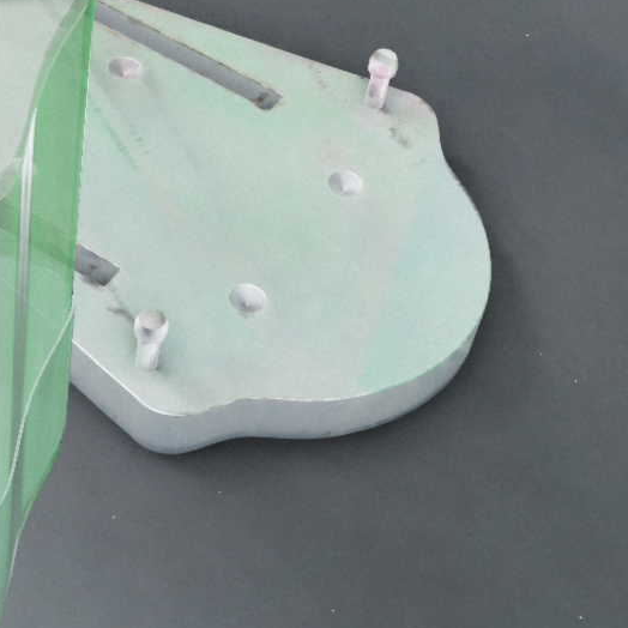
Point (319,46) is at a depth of 0.723 m.
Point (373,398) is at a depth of 0.585 m.
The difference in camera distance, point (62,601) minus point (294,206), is -0.091 m.
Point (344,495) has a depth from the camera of 0.581 m.
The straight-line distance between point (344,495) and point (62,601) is 0.103 m.
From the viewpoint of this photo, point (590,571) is 0.578 m away.
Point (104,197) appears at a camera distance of 0.619 m.
